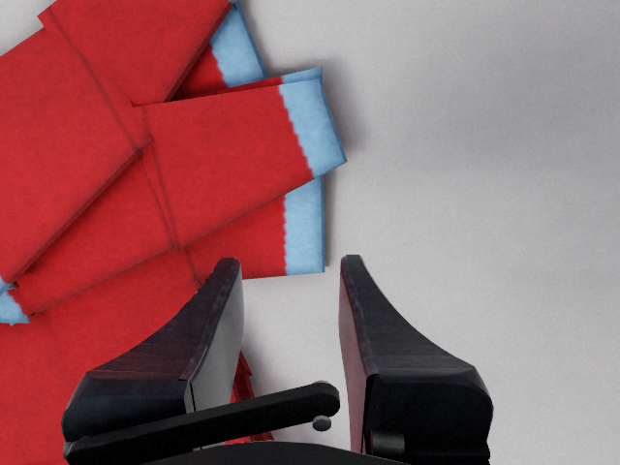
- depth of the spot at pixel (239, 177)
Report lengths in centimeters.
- 21.2 centimetres from the camera.
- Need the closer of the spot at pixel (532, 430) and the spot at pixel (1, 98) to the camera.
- The spot at pixel (1, 98) is nearer the lens.
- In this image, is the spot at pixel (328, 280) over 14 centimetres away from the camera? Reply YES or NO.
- YES
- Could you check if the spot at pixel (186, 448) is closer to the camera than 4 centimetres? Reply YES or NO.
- NO
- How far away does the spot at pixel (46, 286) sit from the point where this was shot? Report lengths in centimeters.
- Roughly 23.2 centimetres.
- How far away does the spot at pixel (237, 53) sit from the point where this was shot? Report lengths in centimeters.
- About 20.5 centimetres from the camera.
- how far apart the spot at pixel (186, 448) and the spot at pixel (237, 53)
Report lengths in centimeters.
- 14.9 centimetres
